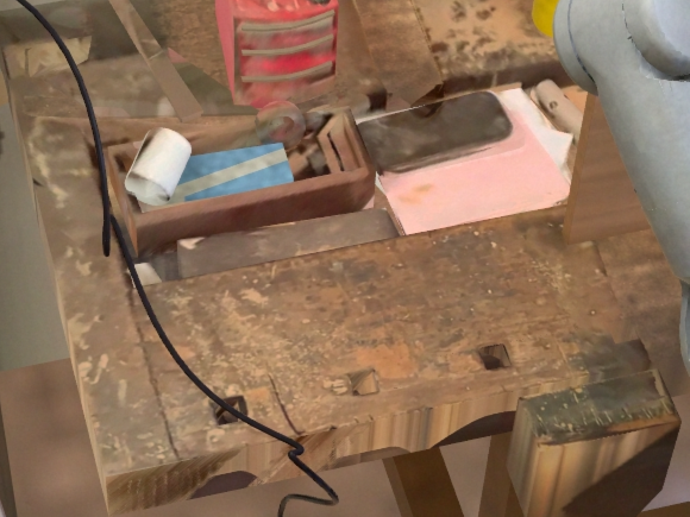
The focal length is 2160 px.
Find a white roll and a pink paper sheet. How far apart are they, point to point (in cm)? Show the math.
White roll: pixel (173, 157), depth ≈ 234.2 cm
Pink paper sheet: pixel (449, 207), depth ≈ 238.9 cm
Gap across the image ≈ 30.7 cm
Depth gap = 238.9 − 234.2 = 4.7 cm
Total distance = √(gap across the image² + depth gap²) = √(30.7² + 4.7²) = 31.1 cm
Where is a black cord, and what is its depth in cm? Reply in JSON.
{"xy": [105, 246], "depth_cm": 228.9}
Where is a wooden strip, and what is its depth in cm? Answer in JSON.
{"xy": [149, 43], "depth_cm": 249.4}
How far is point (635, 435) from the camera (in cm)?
220.6
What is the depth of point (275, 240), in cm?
235.8
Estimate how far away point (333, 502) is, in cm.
226.1
